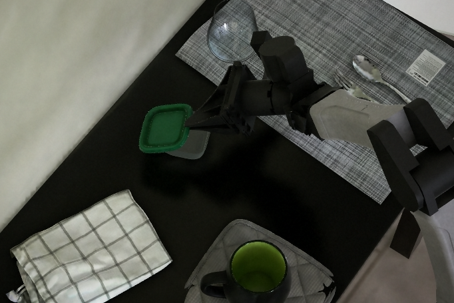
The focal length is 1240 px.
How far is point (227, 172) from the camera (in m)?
2.05
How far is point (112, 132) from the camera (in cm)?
207.8
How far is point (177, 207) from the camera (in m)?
2.02
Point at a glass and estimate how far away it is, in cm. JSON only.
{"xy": [234, 13], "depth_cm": 213.8}
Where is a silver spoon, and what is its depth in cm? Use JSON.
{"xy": [360, 60], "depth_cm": 214.4}
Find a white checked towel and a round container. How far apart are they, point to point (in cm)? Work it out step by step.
White checked towel: pixel (88, 243), depth ≈ 196.4 cm
Round container: pixel (256, 262), depth ≈ 193.7 cm
Offset across the image ≈ 26.8 cm
Depth offset = 196.4 - 193.7 = 2.7 cm
Straight-line distance = √(offset across the image² + depth offset²) = √(26.8² + 2.7²) = 26.9 cm
